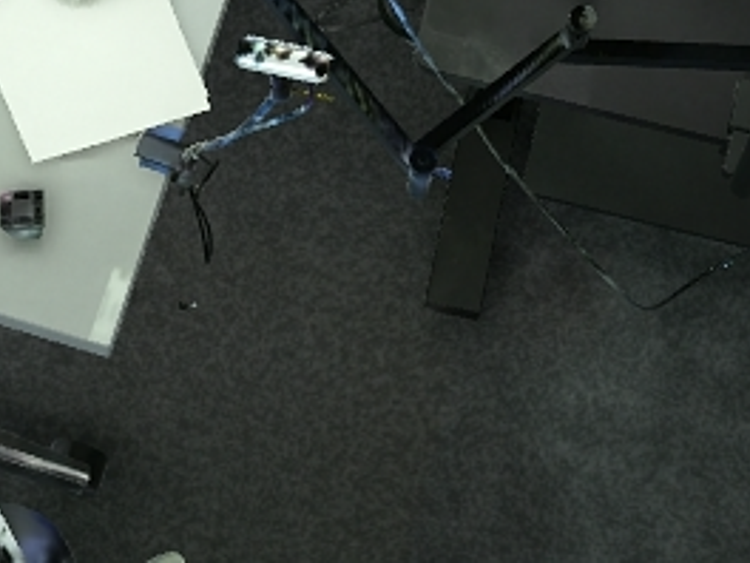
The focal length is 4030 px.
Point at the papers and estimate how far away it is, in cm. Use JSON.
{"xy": [78, 58], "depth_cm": 440.9}
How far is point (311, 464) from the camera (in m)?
5.016
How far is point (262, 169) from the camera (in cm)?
517.1
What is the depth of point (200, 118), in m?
5.197
